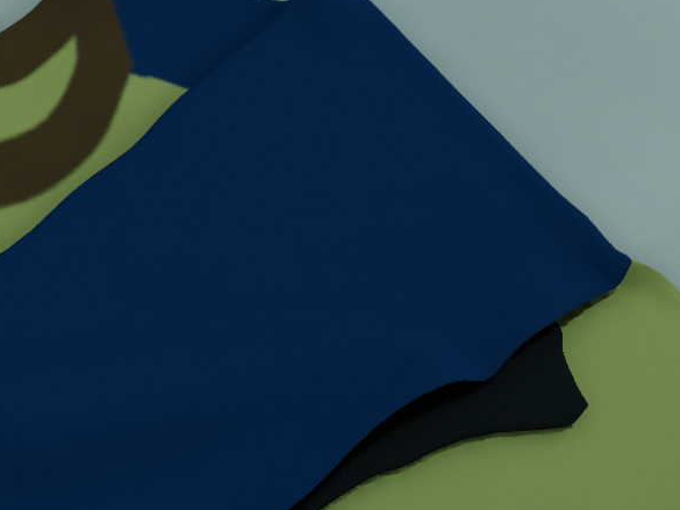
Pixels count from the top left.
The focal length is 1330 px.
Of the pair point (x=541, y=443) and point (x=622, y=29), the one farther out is point (x=622, y=29).
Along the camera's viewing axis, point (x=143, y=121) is 42.5 cm out.
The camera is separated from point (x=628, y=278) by 46.0 cm.
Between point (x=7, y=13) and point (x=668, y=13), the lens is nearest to point (x=7, y=13).
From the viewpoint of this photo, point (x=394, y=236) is 42.7 cm away.
